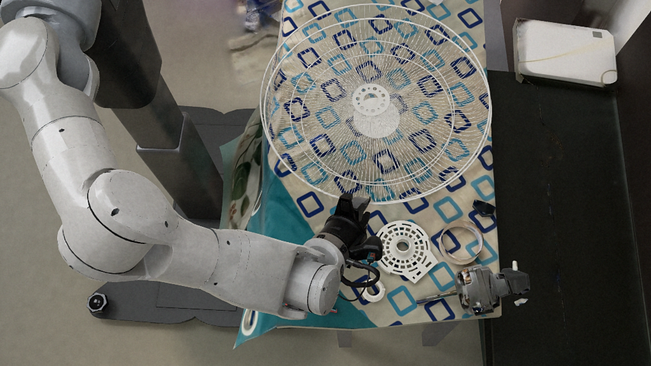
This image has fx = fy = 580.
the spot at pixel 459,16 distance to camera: 1353 millimetres
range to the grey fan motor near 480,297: 1015 millimetres
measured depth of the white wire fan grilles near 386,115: 1216 millimetres
